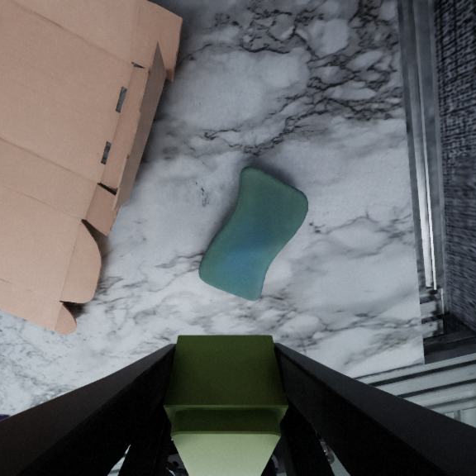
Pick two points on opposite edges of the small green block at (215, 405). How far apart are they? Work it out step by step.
Real size ~ 3.1 cm
Opposite edges: (163, 405), (288, 405)
Size in the image = 288 - 163 = 125 px
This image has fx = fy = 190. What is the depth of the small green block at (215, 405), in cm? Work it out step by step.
Depth = focal length * real size / size in the image = 190 * 3.1 / 125 = 4.7 cm
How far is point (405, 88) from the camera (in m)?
0.16
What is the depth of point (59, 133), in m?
0.16
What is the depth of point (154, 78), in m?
0.11
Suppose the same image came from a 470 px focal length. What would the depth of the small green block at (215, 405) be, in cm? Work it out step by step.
Depth = focal length * real size / size in the image = 470 * 3.1 / 125 = 11.7 cm
